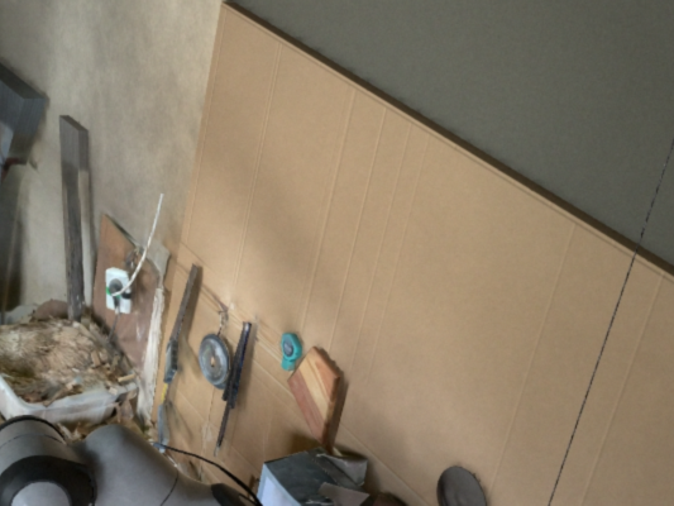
Would you say the wood scraps near (58, 343) is behind the cutting board near (316, 370), depth-wise, from the camera's view?
A: No
B: Yes
B

Would you say the spot at pixel (215, 108) is behind the spot at pixel (554, 287), depth-wise, from the camera's view?
A: Yes
B: No
A

Would you say the spot at pixel (183, 411) is behind the spot at pixel (519, 354), depth-wise, from the camera's view?
A: No
B: Yes
B

Would you say the spot at pixel (15, 351) is behind the spot at pixel (312, 158), depth-wise, from the camera's view?
A: Yes
B: No
A

